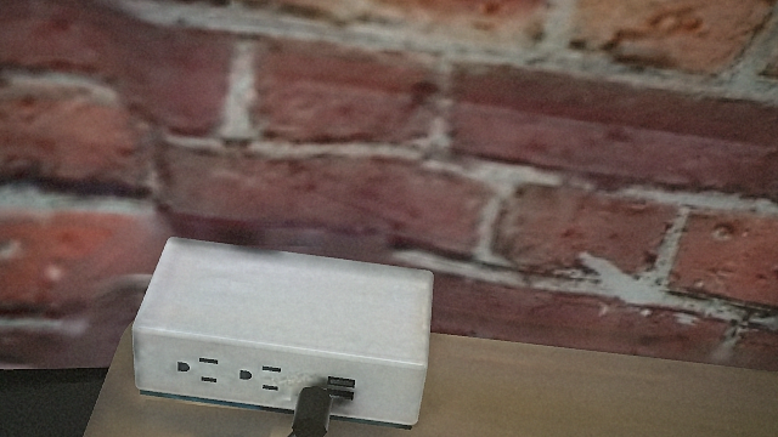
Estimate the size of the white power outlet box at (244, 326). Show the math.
Real size ≈ 13.9 cm
Opposite edges: (137, 313), (429, 351)
Apparent size = √((429 − 137)² + (351 − 313)²) = 294 px
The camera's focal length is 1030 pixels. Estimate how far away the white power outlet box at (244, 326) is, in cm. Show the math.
Distance = focal length × real size ÷ apparent size = 1030 × 13.9 ÷ 294 = 48.7 cm
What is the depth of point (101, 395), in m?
0.51
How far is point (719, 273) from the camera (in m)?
0.55
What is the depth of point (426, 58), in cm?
47.3
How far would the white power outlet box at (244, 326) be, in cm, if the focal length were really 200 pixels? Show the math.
Distance = focal length × real size ÷ apparent size = 200 × 13.9 ÷ 294 = 9.5 cm
